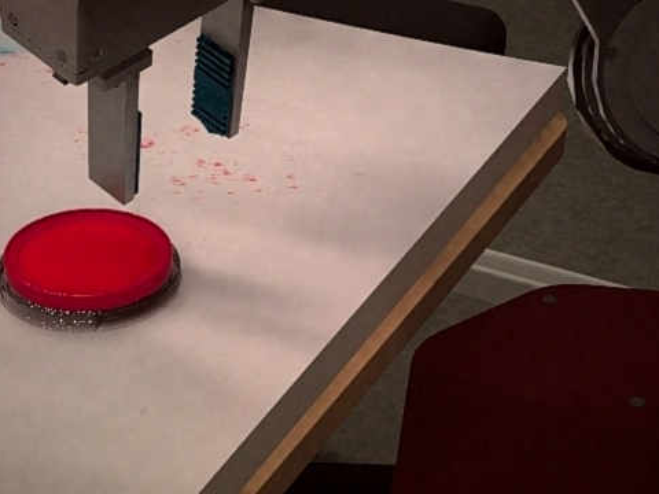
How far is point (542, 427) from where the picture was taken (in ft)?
4.371

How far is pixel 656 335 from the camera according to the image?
1443mm

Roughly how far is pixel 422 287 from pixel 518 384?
0.587 meters

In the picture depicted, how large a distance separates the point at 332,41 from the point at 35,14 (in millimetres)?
385

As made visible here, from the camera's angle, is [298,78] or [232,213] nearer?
[232,213]

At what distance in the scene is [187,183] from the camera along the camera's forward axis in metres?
0.847

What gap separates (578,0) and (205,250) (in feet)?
0.958

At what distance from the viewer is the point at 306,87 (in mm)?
940

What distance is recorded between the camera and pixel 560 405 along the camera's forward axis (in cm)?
135.7

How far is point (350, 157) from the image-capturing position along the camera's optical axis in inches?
34.28

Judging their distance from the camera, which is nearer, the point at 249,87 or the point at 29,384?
the point at 29,384

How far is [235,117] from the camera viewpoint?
2.466 ft

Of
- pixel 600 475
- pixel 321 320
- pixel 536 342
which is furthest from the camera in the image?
pixel 536 342

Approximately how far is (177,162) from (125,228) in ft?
0.301

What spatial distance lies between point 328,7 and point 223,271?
2.402ft

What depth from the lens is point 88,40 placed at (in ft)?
2.029

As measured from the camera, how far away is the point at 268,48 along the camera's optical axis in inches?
38.67

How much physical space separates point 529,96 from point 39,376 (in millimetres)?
345

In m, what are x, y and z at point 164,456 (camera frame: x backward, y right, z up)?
(-0.662, -0.064, -0.081)

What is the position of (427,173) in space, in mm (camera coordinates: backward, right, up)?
(-855, 49, 37)

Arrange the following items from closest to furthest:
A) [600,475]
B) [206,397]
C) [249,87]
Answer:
1. [206,397]
2. [249,87]
3. [600,475]

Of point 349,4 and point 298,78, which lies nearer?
point 298,78

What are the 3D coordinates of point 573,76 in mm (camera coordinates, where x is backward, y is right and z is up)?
(-590, 84, 59)
